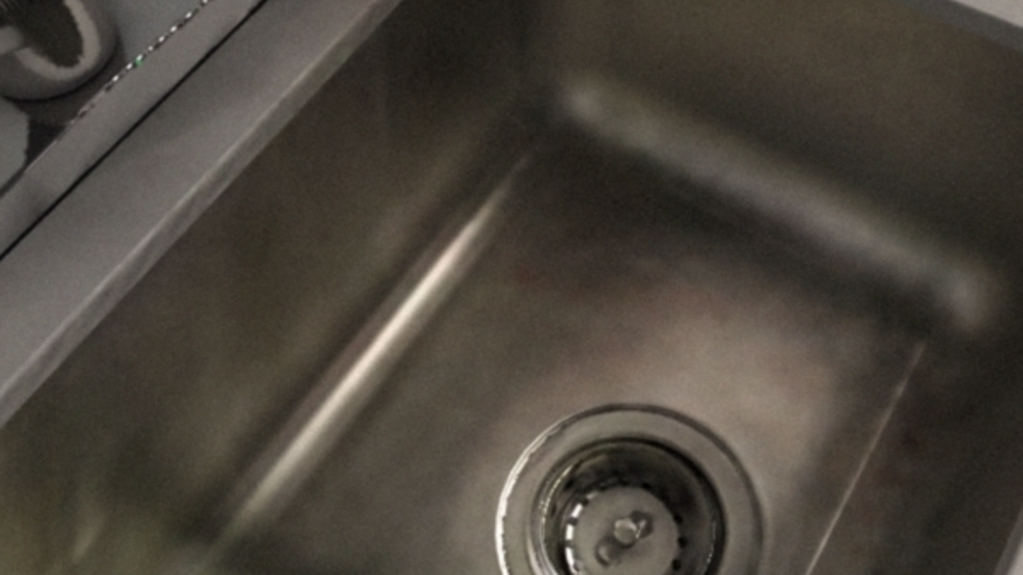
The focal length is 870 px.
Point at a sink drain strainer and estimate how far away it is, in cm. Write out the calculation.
Pixel: (623, 555)
Endpoints: (538, 529), (714, 529)
Apparent size = 714 - 538 = 176 px
Actual size ≈ 8.0 cm
Depth = focal length * actual size / apparent size = 870 * 8.0 / 176 = 39.5 cm
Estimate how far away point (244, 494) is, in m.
0.389
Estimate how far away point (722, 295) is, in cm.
43.2
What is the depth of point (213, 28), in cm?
30.1
